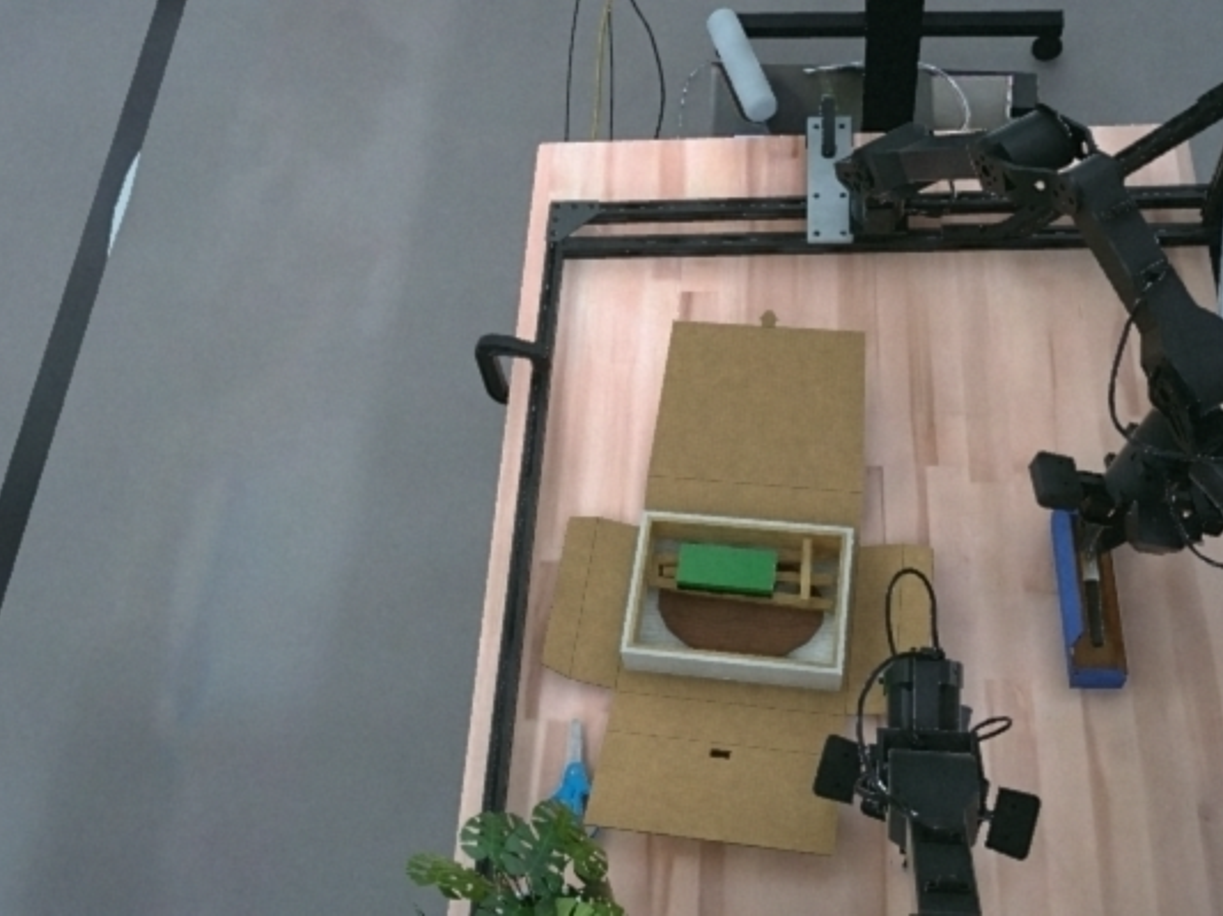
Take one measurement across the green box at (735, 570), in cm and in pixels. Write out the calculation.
Real span ~ 9.4 cm
Edges: (679, 565), (775, 575)
Span in pixels = sqrt((775 - 679)**2 + (575 - 565)**2) = 97 px
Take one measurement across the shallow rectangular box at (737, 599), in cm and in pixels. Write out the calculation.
Real span ~ 20.6 cm
Edges: (631, 591), (846, 609)
Span in pixels = sqrt((846 - 631)**2 + (609 - 591)**2) = 216 px
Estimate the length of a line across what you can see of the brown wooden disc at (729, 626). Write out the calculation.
Real span ~ 14.8 cm
Edges: (660, 617), (812, 637)
Span in pixels = sqrt((812 - 660)**2 + (637 - 617)**2) = 153 px
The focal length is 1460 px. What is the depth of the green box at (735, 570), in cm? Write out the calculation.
Depth = focal length * real span / span in pixels = 1460 * 9.4 / 97 = 141.5 cm
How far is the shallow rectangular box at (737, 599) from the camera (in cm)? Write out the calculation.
Depth = focal length * real span / span in pixels = 1460 * 20.6 / 216 = 139.2 cm
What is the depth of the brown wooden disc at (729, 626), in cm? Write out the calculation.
Depth = focal length * real span / span in pixels = 1460 * 14.8 / 153 = 141.2 cm
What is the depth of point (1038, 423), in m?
1.512
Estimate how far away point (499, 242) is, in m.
2.817
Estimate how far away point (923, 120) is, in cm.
271.1
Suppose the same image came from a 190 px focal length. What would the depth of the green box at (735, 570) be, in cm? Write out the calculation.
Depth = focal length * real span / span in pixels = 190 * 9.4 / 97 = 18.4 cm
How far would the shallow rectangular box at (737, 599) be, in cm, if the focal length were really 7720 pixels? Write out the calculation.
Depth = focal length * real span / span in pixels = 7720 * 20.6 / 216 = 736.3 cm
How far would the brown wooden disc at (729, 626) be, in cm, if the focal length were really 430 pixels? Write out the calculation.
Depth = focal length * real span / span in pixels = 430 * 14.8 / 153 = 41.6 cm
